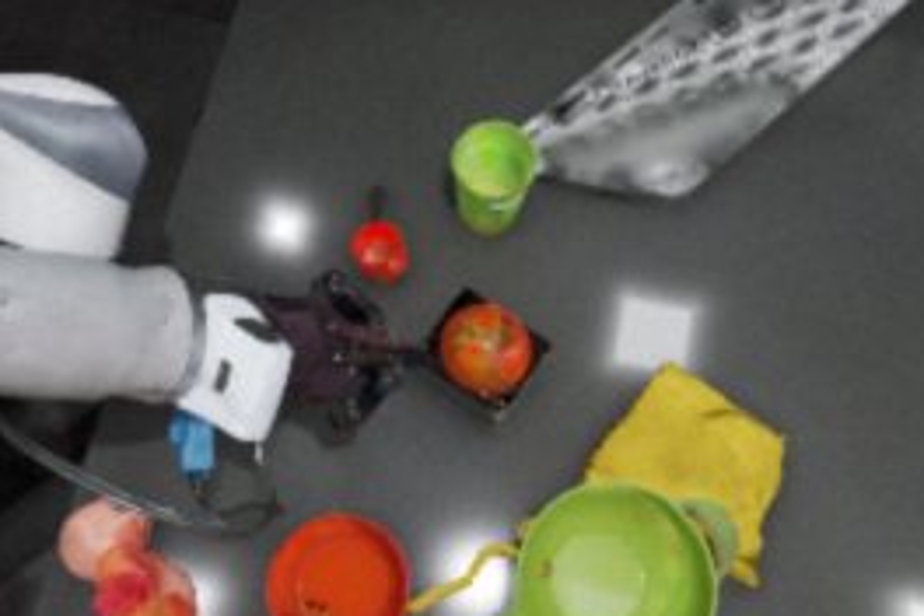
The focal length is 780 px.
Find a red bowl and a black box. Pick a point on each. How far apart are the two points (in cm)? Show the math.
Red bowl: pixel (330, 551), depth ~ 79.9 cm
Black box: pixel (495, 369), depth ~ 74.7 cm
Gap across the image ~ 25.0 cm
Depth gap = 79.9 - 74.7 = 5.2 cm
Total distance = sqrt(gap across the image**2 + depth gap**2) = sqrt(25.0**2 + 5.2**2) = 25.5 cm
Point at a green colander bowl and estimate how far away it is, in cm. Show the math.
Pixel: (614, 589)
Edge pixels: (522, 542), (713, 615)
Size in the image = sqrt((713 - 522)**2 + (615 - 542)**2) = 204 px
Physical size ~ 19.0 cm
Depth = focal length * physical size / size in the image = 780 * 19.0 / 204 = 72.6 cm
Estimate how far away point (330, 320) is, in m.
0.581
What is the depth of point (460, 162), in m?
0.839
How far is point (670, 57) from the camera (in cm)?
93.0
